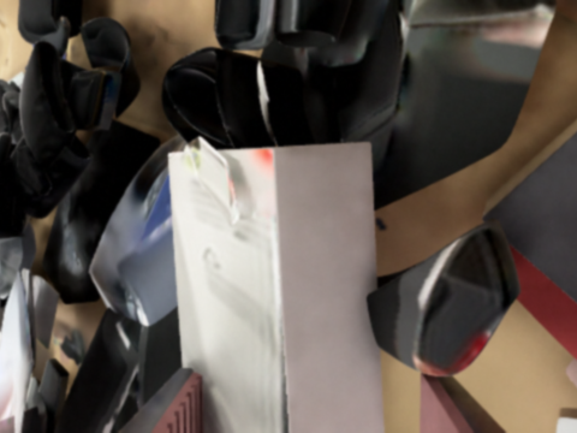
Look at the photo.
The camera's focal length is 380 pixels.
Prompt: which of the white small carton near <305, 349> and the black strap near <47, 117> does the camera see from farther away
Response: The black strap.

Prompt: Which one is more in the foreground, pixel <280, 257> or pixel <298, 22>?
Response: Pixel <280, 257>.

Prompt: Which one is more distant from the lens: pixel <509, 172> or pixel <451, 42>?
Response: Pixel <509, 172>.

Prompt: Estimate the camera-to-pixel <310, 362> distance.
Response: 8.2 cm.

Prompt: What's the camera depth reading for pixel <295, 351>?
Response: 7.9 cm.

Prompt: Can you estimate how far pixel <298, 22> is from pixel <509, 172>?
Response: 9.3 cm.

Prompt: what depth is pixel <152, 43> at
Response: 22.8 cm.

